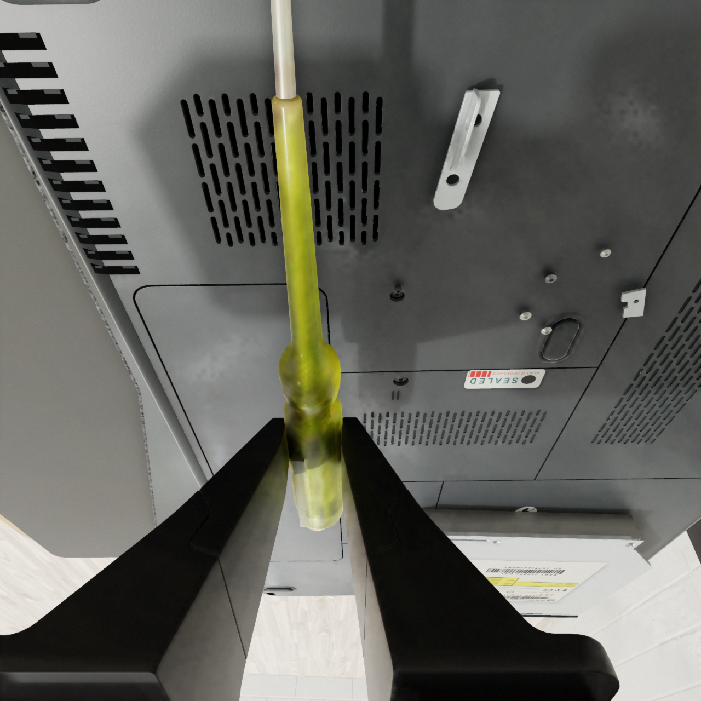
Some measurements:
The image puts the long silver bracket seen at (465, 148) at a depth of 9.9 cm.
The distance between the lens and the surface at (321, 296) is 13.7 cm.
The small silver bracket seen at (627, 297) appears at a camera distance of 13.5 cm.
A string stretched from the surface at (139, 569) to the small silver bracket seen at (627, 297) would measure 12.9 cm.
